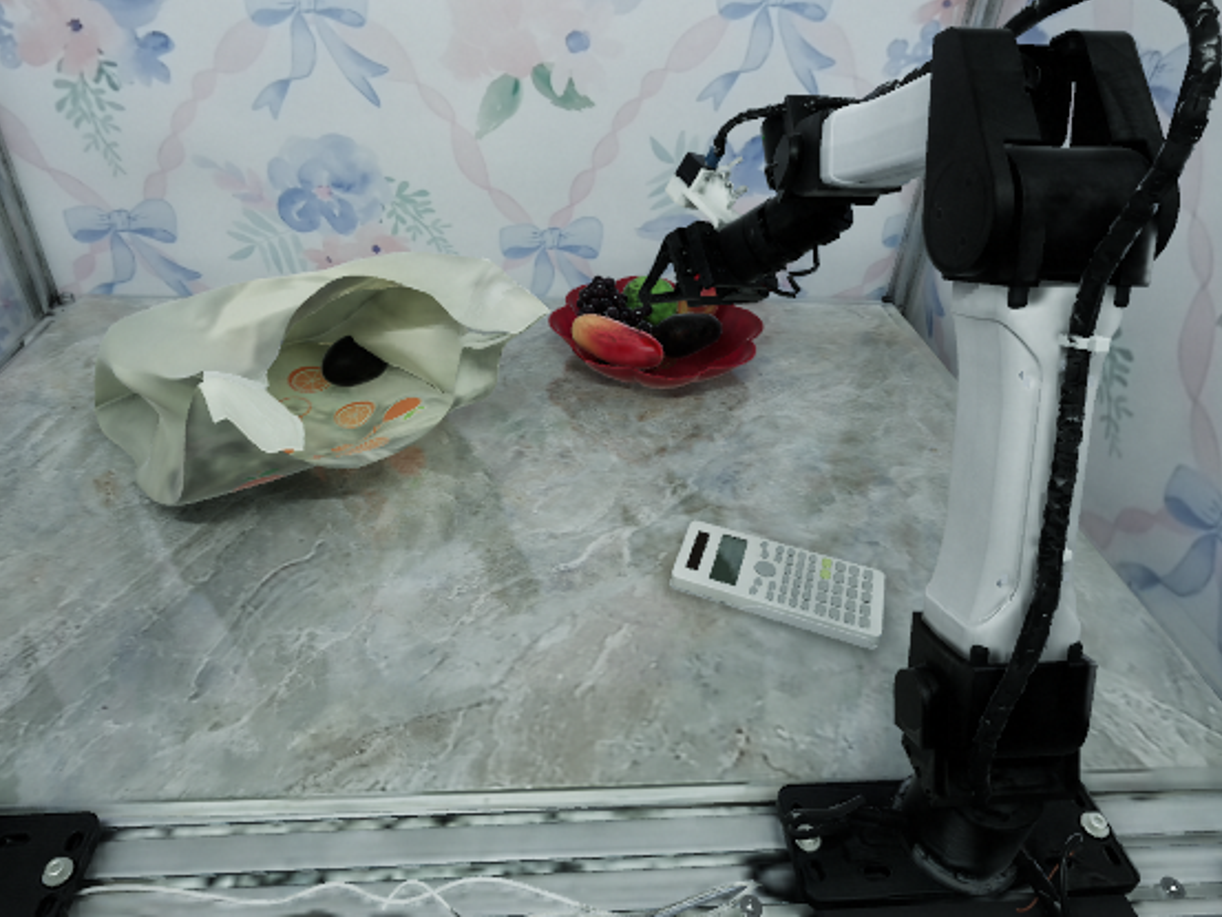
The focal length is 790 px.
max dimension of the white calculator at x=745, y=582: 165 millimeters
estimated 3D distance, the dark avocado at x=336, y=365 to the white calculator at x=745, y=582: 490 millimeters
